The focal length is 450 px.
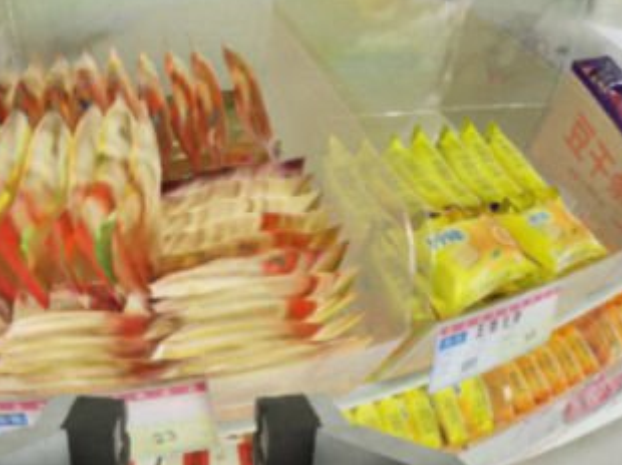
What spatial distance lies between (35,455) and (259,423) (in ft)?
0.137

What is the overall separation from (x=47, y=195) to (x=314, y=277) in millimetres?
145

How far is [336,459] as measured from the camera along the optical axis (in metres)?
0.069

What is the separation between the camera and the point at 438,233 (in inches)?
11.28

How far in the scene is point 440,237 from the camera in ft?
0.929

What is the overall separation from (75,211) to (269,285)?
110 mm

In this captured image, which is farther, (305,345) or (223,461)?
(223,461)

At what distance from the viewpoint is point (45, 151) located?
183mm

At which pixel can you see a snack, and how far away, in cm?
(137, 227), 21.3 cm

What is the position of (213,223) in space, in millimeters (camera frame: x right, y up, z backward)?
(-60, 5, -270)

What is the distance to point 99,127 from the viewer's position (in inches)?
8.07

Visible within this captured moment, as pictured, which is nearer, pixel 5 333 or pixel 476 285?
pixel 5 333

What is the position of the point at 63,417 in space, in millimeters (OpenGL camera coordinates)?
(-41, -34, -65)

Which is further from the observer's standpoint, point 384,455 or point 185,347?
point 185,347

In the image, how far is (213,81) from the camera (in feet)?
0.967

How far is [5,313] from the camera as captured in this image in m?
0.195

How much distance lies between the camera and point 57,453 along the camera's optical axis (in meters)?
0.059

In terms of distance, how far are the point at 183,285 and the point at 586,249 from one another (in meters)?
0.310
